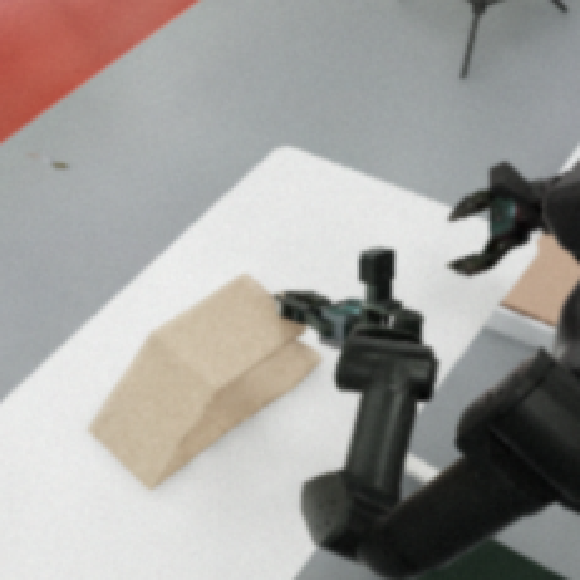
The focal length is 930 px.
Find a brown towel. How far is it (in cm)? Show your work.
Position in the image: (202, 392)
Edges: (103, 446), (281, 317)
Apparent size = sqrt((281 - 103)**2 + (446 - 317)**2) = 220 px
Physical size ~ 35.5 cm
Depth = focal length * physical size / apparent size = 930 * 35.5 / 220 = 150.1 cm
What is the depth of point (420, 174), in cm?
317.7
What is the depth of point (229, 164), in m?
3.286
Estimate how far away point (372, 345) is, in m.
1.238
